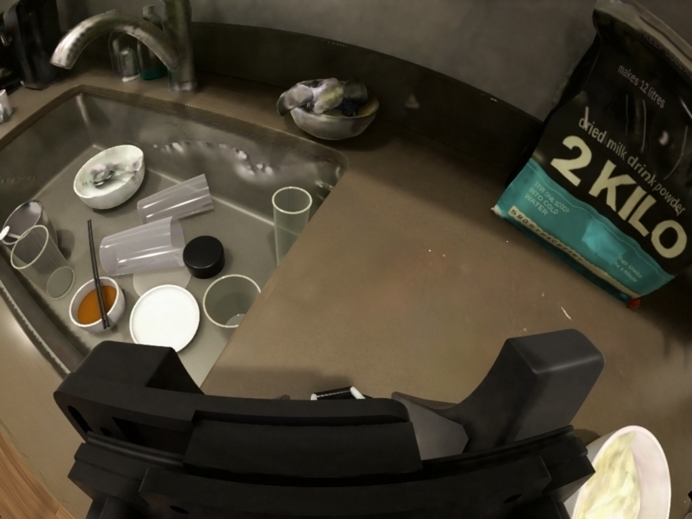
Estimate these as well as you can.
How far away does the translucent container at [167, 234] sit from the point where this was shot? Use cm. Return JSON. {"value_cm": 41.0}
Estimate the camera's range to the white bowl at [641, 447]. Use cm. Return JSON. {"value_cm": 15.9}
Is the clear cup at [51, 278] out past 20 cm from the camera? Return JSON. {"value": true}
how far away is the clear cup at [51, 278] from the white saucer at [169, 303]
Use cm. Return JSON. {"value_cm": 22.3}
